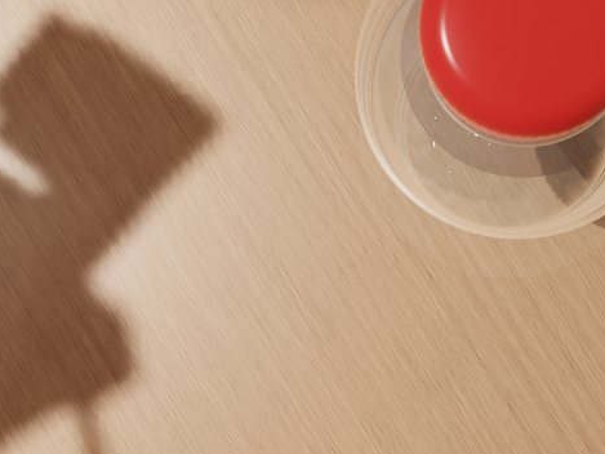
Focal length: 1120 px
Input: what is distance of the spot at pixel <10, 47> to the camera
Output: 38.0 centimeters
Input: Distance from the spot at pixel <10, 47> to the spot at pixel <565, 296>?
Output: 20.2 centimeters
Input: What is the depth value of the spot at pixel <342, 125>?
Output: 36.2 centimeters
